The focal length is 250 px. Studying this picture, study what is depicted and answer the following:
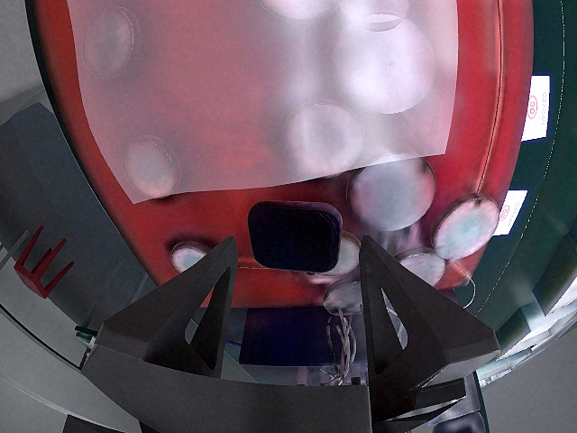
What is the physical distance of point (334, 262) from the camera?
12.0 centimetres

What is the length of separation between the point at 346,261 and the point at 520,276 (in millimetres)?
265

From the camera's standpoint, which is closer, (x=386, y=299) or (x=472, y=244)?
(x=472, y=244)

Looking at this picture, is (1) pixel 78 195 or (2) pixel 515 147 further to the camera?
(1) pixel 78 195

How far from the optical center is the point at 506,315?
0.265 metres

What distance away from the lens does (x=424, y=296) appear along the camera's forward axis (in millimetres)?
63

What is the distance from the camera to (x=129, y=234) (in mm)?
145

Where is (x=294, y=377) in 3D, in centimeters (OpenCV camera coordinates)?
(0.5, 12.9, 17.0)

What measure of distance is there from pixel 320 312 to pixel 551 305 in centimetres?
32.4

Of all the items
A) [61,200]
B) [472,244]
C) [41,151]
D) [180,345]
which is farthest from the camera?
[61,200]

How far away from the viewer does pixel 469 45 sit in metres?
0.066

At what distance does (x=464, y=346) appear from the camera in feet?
0.136

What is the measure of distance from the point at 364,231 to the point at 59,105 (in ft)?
0.623

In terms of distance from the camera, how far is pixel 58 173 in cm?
101.9

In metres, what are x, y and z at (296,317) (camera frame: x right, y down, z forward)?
(0.006, 0.078, 0.180)

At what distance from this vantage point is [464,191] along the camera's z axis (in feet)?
0.362

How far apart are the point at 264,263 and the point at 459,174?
11.2 cm
